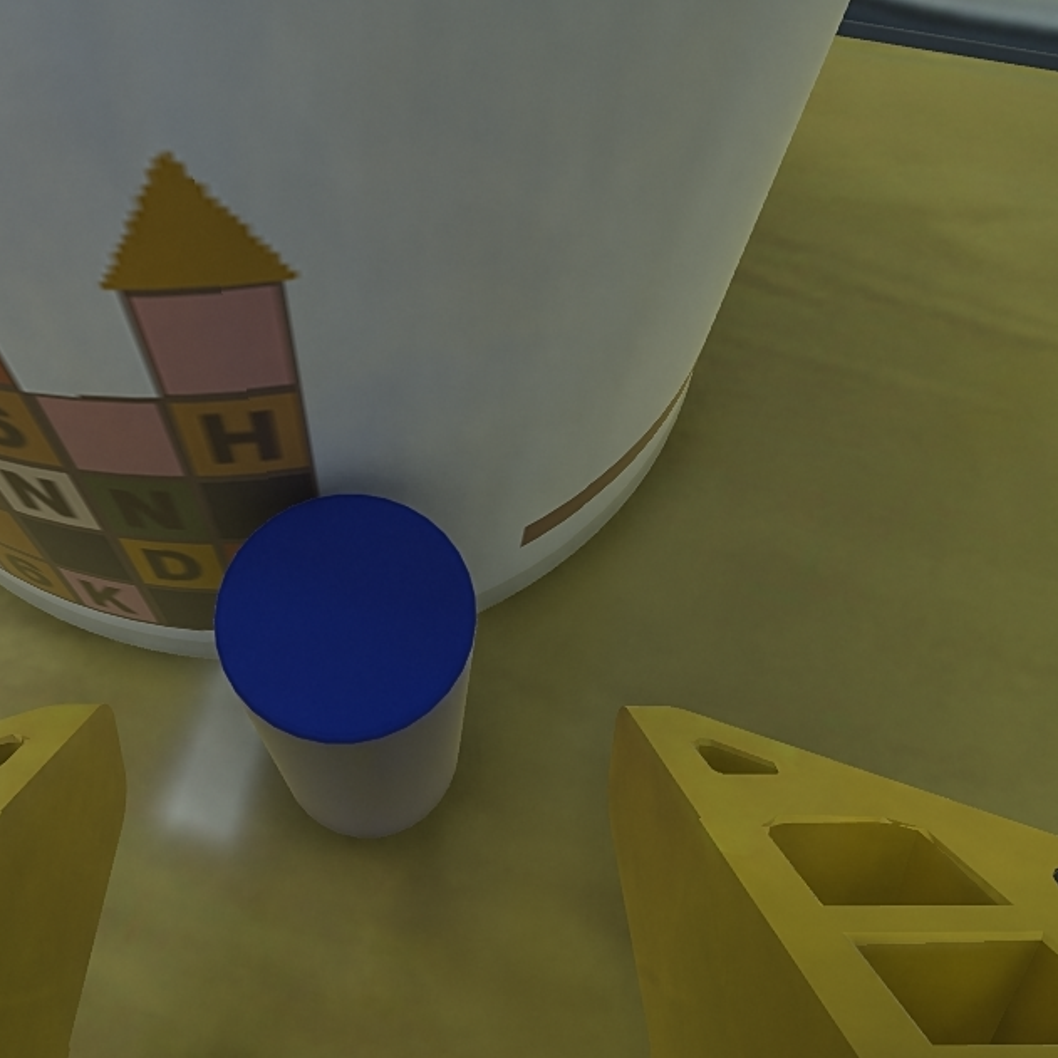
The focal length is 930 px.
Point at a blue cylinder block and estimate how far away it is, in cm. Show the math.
Pixel: (295, 644)
Opposite edges: (251, 722), (475, 596)
Size in the image = √((475 - 251)² + (722 - 596)²) = 257 px
Physical size ≈ 2.7 cm
Depth = focal length · physical size / size in the image = 930 · 2.7 / 257 = 9.8 cm
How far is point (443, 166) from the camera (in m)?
0.074
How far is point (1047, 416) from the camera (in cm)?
18.1
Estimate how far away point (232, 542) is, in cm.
12.0
